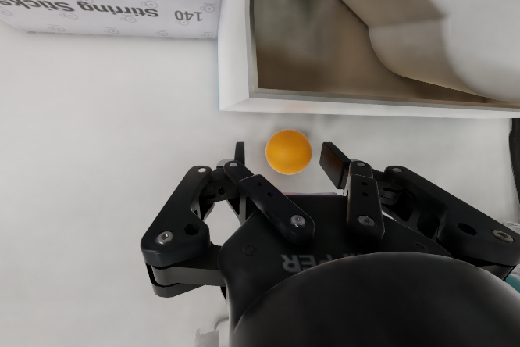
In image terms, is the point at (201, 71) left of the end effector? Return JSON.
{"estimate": true}
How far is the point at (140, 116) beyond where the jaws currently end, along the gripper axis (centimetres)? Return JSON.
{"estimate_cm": 0.6}
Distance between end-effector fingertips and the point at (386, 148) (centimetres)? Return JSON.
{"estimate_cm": 13.3}
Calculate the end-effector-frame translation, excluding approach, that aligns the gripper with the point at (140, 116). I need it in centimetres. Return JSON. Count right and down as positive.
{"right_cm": -12.1, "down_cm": -2.9}
